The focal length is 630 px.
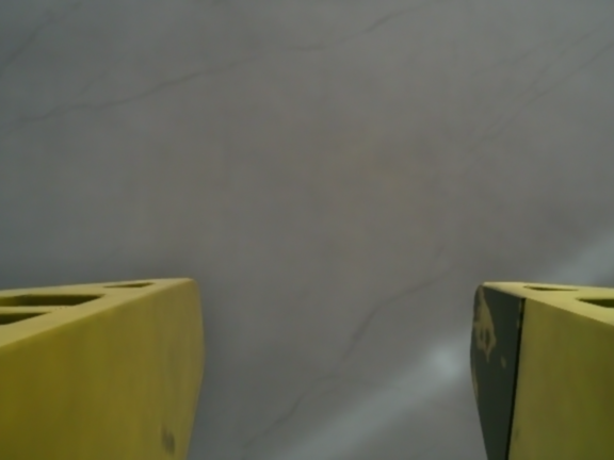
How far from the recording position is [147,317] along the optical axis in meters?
0.066

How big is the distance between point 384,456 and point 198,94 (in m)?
0.084

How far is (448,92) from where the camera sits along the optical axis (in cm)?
12.0

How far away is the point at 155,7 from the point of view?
0.375 ft

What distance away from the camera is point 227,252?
0.407ft

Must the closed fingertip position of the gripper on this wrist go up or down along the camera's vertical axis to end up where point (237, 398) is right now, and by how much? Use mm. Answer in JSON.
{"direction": "down", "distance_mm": 21}

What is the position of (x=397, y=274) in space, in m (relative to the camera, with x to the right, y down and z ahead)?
(0.018, 0.009, 0.127)

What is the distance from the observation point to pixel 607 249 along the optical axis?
0.129 meters

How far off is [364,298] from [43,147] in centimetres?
6.7

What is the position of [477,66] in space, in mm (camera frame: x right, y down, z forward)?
(32, -31, 120)

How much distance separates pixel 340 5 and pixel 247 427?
85mm

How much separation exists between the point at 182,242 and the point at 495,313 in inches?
2.61

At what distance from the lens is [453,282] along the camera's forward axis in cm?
12.8

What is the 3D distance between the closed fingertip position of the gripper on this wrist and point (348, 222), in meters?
0.036

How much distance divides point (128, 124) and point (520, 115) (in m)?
0.075

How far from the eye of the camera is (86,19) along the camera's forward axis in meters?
0.114

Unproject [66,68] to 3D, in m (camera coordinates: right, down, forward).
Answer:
(-0.043, -0.029, 0.115)

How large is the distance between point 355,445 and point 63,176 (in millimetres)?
80

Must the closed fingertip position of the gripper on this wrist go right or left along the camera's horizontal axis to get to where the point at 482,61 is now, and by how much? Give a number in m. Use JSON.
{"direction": "right", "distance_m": 0.029}

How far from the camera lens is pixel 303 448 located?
0.133 metres

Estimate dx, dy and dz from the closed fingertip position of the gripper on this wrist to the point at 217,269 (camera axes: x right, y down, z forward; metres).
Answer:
(-0.021, -0.005, 0.033)

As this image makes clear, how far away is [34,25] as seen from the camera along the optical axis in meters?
0.114
